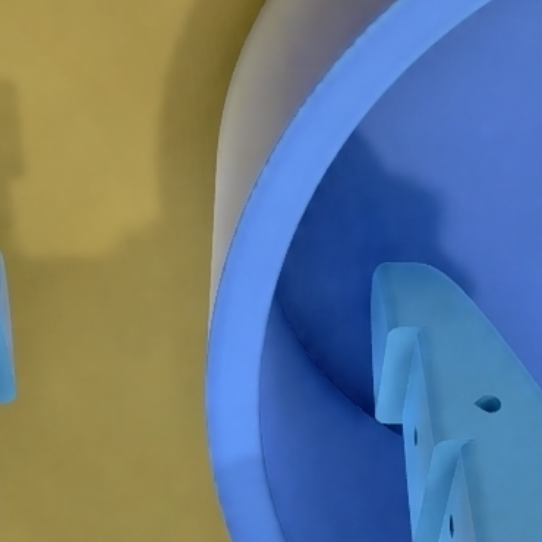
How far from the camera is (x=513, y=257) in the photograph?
0.489 ft

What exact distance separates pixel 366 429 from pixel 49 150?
48 mm

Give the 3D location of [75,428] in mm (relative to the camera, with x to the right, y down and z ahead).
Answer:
(-24, 19, 161)

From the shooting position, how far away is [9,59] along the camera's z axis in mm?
144

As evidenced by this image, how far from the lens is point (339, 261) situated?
149 millimetres

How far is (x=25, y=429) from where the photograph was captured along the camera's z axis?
161 millimetres

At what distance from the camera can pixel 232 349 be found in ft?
0.318

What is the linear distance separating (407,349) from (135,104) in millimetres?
63

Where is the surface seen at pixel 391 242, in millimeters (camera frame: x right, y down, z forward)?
(14, -3, 148)

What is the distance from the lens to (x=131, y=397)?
0.159 m

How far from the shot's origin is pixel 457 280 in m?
0.150

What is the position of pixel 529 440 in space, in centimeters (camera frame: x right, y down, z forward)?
(1.6, 1.1, 8.4)

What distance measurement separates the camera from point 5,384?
99 mm

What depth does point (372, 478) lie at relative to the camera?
5.56 inches
